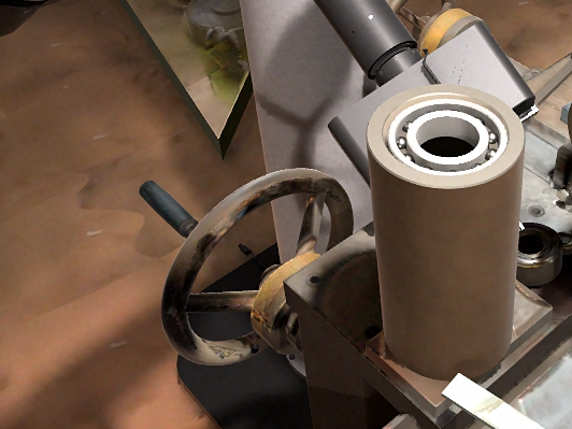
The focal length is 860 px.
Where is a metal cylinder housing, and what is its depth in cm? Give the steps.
Position in the image: (457, 295)
Edge pixels: (375, 238), (519, 225)
Size in pixels = √((519 − 375)² + (238 − 225)²) = 145 px
True size ≈ 8.8 cm
Distance = focal length × true size ÷ size in pixels = 860 × 8.8 ÷ 145 = 52.2 cm
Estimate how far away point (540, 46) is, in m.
2.117
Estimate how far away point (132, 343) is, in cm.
149.7
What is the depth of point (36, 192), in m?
1.766
